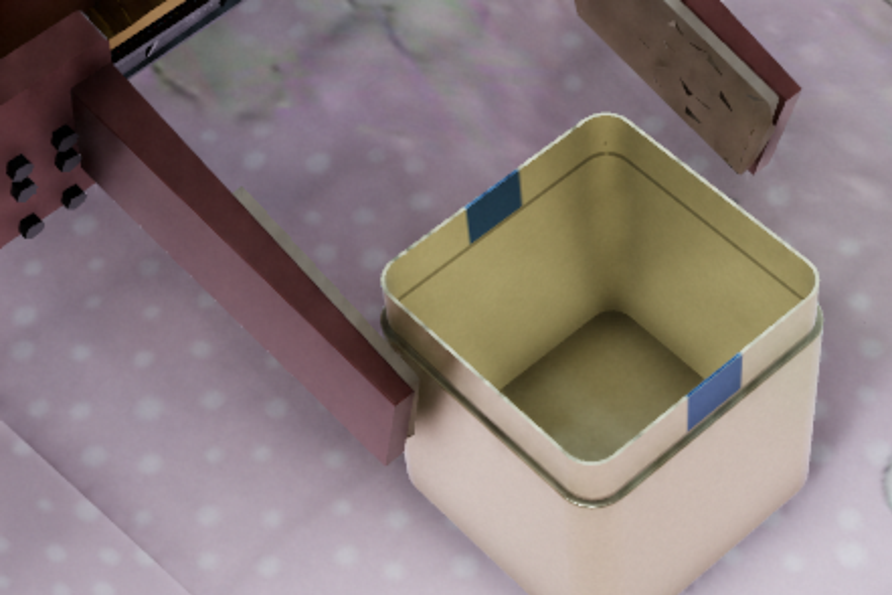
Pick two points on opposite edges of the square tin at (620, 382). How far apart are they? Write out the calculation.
Actual size ~ 6.5 cm
Endpoints: (467, 204), (750, 534)
Size in pixels = sqrt((750 - 467)**2 + (534 - 204)**2) = 435 px
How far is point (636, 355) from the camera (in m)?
0.343
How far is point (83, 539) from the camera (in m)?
0.332
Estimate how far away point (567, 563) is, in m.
0.298
